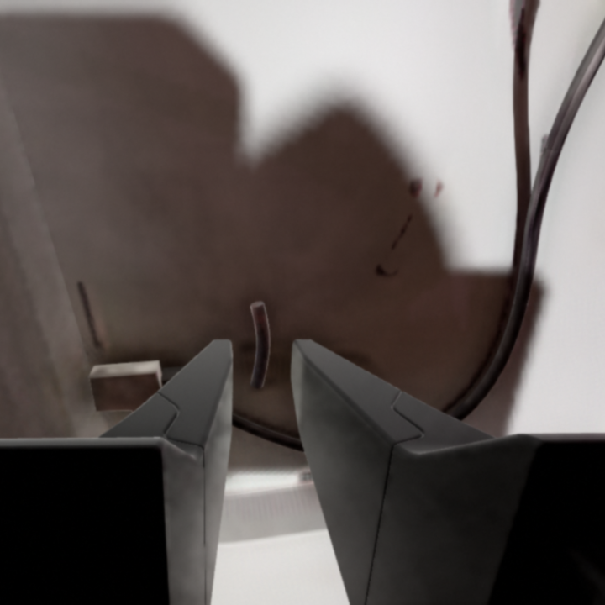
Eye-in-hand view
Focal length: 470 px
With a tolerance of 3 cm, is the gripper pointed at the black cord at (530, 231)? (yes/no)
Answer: No
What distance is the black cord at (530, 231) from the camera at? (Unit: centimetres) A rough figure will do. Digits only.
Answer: 11
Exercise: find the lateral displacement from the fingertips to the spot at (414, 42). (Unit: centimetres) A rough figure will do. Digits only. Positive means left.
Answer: -3
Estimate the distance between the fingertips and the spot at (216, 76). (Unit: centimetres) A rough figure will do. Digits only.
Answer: 6
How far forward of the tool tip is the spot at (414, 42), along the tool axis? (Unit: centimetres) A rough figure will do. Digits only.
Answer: 1
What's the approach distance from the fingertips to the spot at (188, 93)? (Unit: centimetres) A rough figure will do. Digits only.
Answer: 1
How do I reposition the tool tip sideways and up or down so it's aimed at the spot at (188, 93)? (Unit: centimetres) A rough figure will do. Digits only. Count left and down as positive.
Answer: (+2, -6)
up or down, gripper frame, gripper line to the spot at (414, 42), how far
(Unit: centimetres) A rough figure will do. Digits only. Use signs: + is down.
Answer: -7
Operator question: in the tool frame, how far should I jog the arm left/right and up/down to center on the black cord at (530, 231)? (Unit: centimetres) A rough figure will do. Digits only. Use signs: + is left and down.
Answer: (-6, -3)
